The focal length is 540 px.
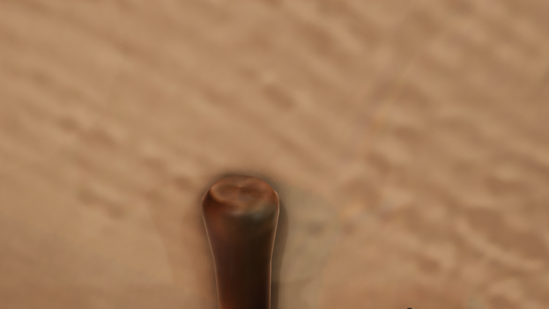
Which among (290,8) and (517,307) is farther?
(517,307)

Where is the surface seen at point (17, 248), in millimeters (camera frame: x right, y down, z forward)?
(-53, 19, 111)

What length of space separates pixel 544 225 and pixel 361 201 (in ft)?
0.12

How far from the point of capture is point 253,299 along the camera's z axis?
103mm

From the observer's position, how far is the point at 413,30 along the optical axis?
3.75 inches

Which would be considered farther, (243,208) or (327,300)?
(327,300)

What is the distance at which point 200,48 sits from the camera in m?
0.10

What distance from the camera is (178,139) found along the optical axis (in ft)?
0.34

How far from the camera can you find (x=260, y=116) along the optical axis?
0.331 ft

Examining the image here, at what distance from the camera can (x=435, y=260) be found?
0.11 m

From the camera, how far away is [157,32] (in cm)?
9.5

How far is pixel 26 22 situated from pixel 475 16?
79mm

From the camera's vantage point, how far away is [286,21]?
0.10 metres

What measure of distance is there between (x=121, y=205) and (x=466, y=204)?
0.226 ft

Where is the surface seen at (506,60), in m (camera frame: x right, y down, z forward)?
(0.042, -0.017, 0.097)
